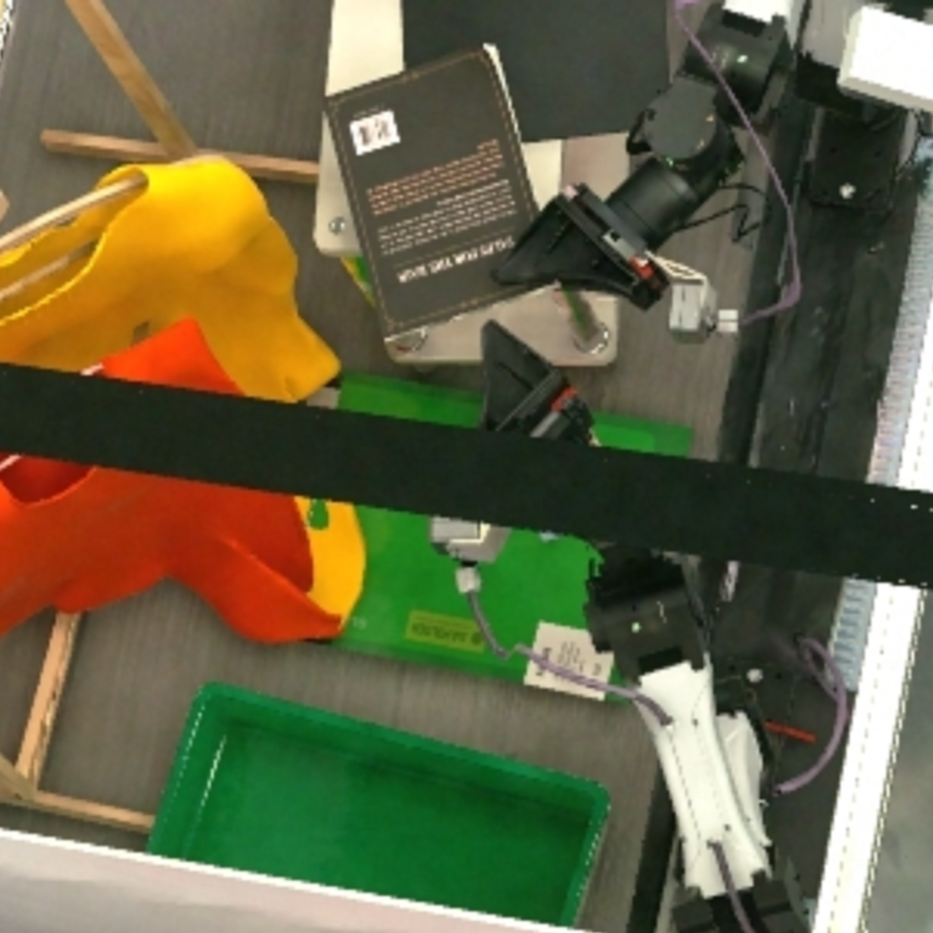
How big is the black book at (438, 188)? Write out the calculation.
Physical size ≈ 21.3 cm
Opposite edges: (407, 68), (472, 315)
Size in pixels = √((472 − 407)² + (315 − 68)²) = 255 px
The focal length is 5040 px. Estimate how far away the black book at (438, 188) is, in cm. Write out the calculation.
Distance from the camera = focal length × physical size ÷ size in pixels = 5040 × 21.3 ÷ 255 = 421.0 cm
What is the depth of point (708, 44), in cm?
394.2
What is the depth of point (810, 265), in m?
4.364
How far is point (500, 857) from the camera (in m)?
4.290
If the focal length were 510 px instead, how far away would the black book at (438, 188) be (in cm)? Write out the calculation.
Distance from the camera = focal length × physical size ÷ size in pixels = 510 × 21.3 ÷ 255 = 42.6 cm
